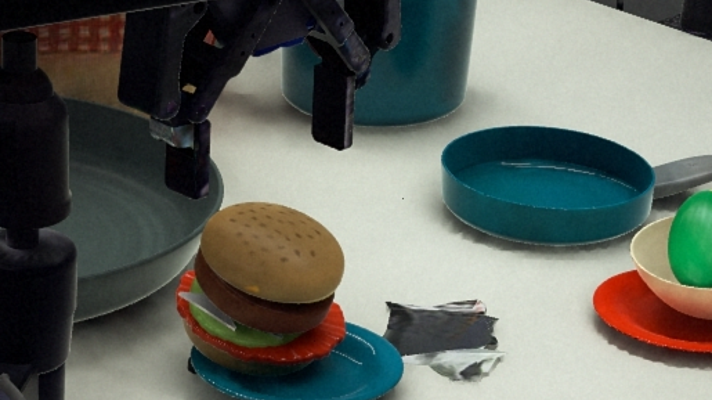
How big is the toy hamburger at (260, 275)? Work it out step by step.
True size ≈ 8.0 cm
Endpoints: (260, 202), (260, 376)
Apparent size = 376 − 202 = 174 px
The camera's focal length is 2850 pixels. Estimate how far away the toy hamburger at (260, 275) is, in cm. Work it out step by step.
Depth = focal length × true size ÷ apparent size = 2850 × 8.0 ÷ 174 = 131.0 cm
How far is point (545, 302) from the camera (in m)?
1.41
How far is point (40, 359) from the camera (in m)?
0.85
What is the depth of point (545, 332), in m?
1.37
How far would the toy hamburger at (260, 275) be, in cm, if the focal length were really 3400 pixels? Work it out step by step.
Depth = focal length × true size ÷ apparent size = 3400 × 8.0 ÷ 174 = 156.3 cm
